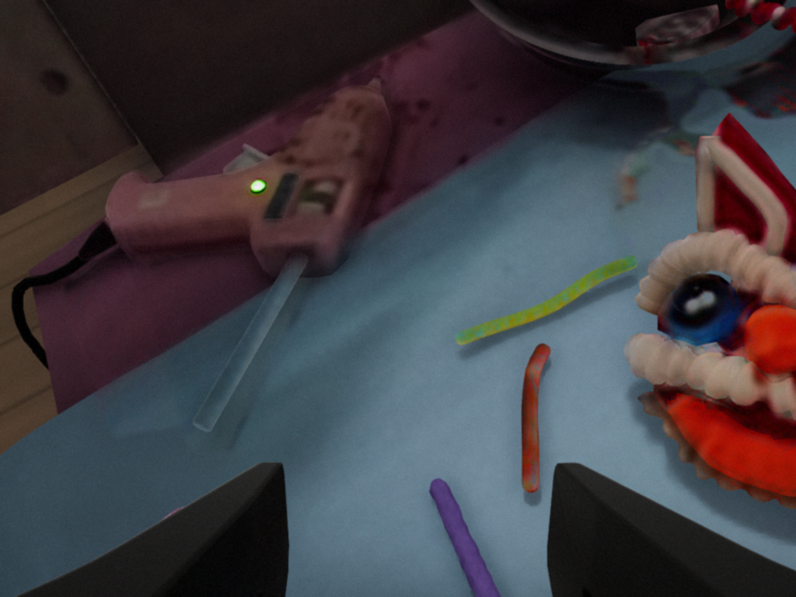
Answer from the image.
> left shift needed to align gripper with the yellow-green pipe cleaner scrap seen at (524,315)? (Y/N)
N.
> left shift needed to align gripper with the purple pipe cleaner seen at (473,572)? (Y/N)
N.
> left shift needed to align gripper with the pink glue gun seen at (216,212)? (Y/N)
Y.
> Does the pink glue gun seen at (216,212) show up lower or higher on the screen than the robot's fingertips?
Higher.
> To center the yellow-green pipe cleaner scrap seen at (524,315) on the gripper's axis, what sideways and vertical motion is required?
Right by 4.1 cm and down by 3.7 cm.
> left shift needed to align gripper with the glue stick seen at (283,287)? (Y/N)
Y.
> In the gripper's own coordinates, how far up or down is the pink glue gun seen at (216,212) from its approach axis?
Down by 1.4 cm.
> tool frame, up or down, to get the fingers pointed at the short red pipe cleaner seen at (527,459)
Down.
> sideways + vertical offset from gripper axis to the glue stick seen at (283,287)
Left by 4.6 cm and down by 3.5 cm.
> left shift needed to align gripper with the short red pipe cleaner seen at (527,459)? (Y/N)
N.
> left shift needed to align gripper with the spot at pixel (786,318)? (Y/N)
N.
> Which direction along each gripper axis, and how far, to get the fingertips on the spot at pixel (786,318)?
Right by 9.2 cm, down by 1.1 cm and forward by 8.8 cm.
